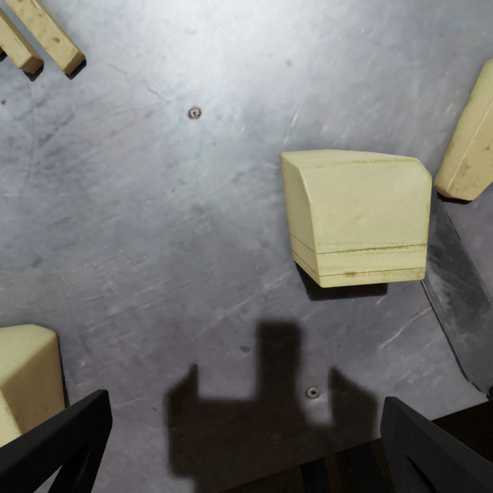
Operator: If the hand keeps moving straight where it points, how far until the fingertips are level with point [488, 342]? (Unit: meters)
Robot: About 0.117 m.
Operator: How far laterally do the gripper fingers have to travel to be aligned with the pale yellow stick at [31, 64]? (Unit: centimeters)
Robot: About 12.2 cm to the left.
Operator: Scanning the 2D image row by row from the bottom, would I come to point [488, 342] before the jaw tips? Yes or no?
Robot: No.
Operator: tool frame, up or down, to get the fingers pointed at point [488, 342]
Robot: It's down in the gripper's frame.
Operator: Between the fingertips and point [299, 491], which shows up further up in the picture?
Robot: In the picture, the fingertips appear further up.
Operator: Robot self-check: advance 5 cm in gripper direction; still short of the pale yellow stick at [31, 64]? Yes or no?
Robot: Yes
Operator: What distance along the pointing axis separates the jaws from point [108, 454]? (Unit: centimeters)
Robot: 10.8 cm from the fingertips.
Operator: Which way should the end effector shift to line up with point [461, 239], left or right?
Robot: The answer is right.
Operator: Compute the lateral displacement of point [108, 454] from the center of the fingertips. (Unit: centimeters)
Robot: Best guess: 11.0 cm to the left.
